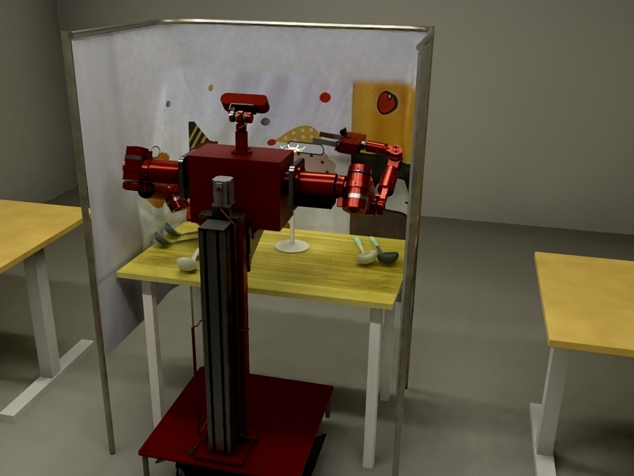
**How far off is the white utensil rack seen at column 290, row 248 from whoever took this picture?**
Approximately 278 cm.

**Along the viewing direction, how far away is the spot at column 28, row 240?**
286 cm from the camera.

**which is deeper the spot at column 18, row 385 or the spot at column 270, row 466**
Farther: the spot at column 18, row 385

